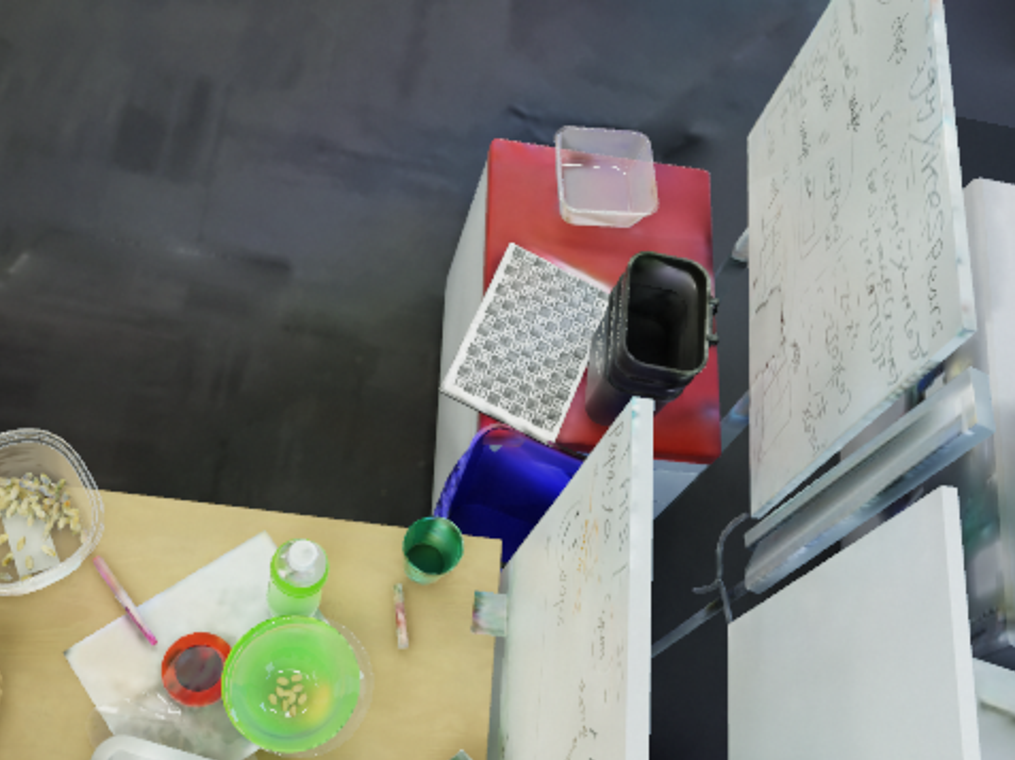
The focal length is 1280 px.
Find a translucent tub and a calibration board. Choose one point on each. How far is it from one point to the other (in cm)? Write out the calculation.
Translucent tub: at (596, 179), depth ≈ 220.1 cm
Calibration board: at (545, 350), depth ≈ 203.5 cm
Offset across the image ≈ 31.1 cm
Depth offset = 220.1 - 203.5 = 16.6 cm
Total distance = sqrt(offset across the image^2 + depth offset^2) = sqrt(31.1^2 + 16.6^2) = 35.3 cm
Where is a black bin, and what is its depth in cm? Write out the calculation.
Location: (662, 314)
Edge pixels: (665, 383), (673, 255)
Size in pixels = sqrt((673 - 665)^2 + (383 - 255)^2) = 128 px
Real size ≈ 19.5 cm
Depth = focal length * real size / size in pixels = 1280 * 19.5 / 128 = 195.0 cm
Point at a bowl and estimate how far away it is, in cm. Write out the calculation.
Location: (347, 678)
Edge pixels: (223, 686), (373, 686)
Size in pixels = 373 - 223 = 150 px
Real size ≈ 17.1 cm
Depth = focal length * real size / size in pixels = 1280 * 17.1 / 150 = 145.9 cm
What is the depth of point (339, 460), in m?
2.480
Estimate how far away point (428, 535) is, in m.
1.648
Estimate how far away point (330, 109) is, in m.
2.802
